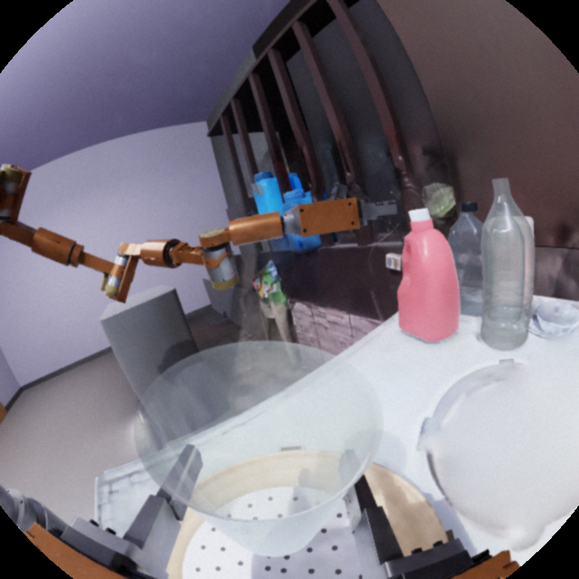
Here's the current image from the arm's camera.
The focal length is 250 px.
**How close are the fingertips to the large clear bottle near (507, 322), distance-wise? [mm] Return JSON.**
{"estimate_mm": 424}

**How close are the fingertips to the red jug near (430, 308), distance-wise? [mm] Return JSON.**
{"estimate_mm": 398}

